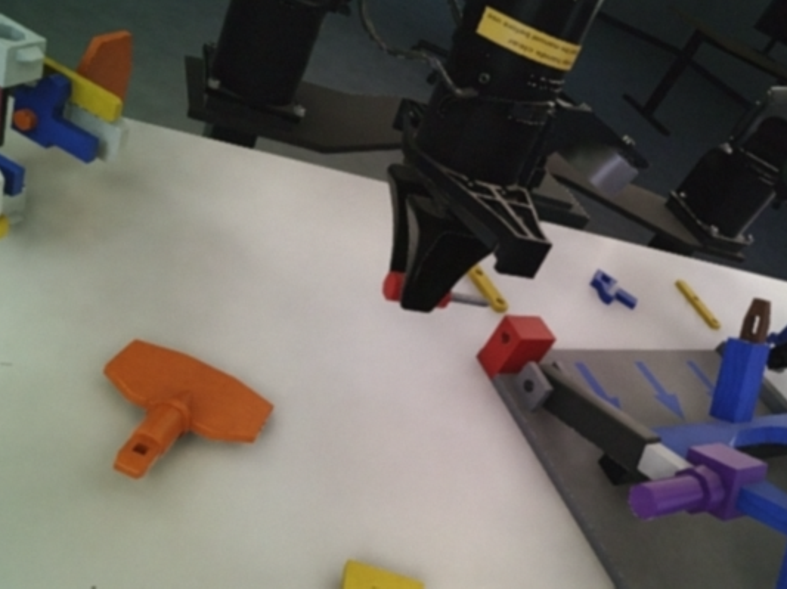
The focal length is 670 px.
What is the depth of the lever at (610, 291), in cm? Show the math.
Real size: about 4.3 cm
Edges: (593, 276), (627, 306)
Size in the image = sqrt((627 - 593)^2 + (306 - 276)^2) = 45 px
Distance from the camera = focal length * real size / size in the image = 670 * 4.3 / 45 = 64.0 cm
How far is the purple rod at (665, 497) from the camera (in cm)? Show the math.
Real size: about 1.7 cm
Edges: (661, 478), (670, 513)
Size in the image = sqrt((670 - 661)^2 + (513 - 478)^2) = 36 px
Distance from the camera = focal length * real size / size in the image = 670 * 1.7 / 36 = 31.6 cm
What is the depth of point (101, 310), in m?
0.343
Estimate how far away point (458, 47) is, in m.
0.309
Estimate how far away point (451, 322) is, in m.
0.475
